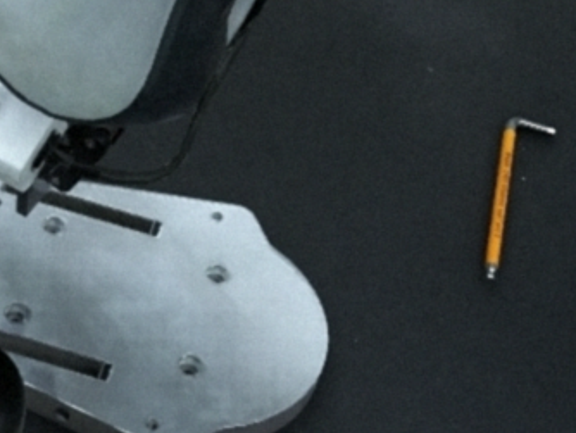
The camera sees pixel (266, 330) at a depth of 0.829 meters.
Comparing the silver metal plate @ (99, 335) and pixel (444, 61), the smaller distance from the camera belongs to the silver metal plate @ (99, 335).
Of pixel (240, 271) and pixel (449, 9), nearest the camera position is pixel (240, 271).
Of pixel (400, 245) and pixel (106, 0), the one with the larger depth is pixel (400, 245).
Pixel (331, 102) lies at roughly 1.008 meters from the camera.
